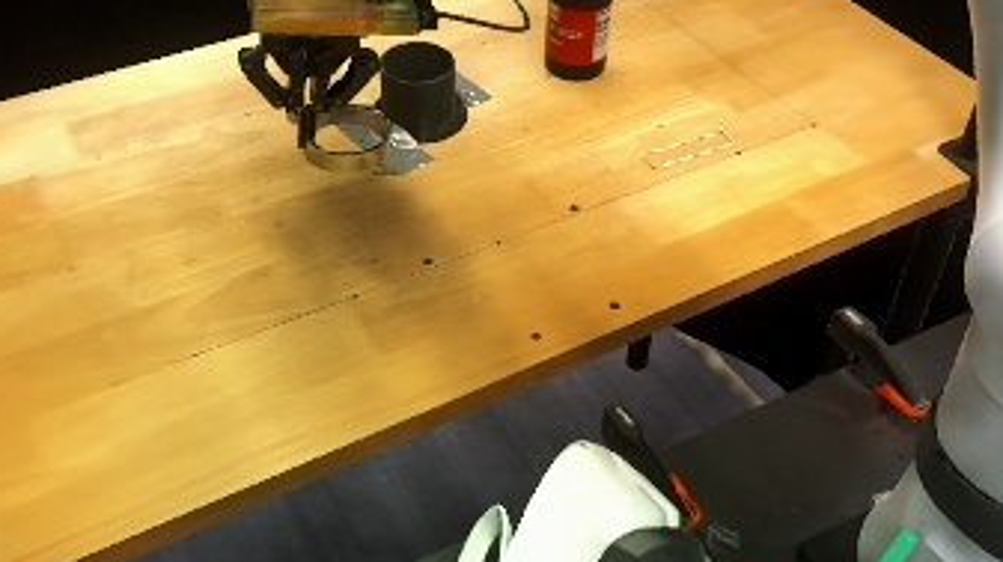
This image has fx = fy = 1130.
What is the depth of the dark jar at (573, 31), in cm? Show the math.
Real size ≈ 7.1 cm
Opposite edges: (544, 30), (610, 33)
Size in the image = √((610 − 544)² + (33 − 30)²) = 66 px
Depth = focal length × real size ÷ size in the image = 1130 × 7.1 ÷ 66 = 121.6 cm
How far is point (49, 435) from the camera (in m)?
0.89
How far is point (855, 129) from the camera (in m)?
1.20
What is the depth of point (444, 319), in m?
0.98
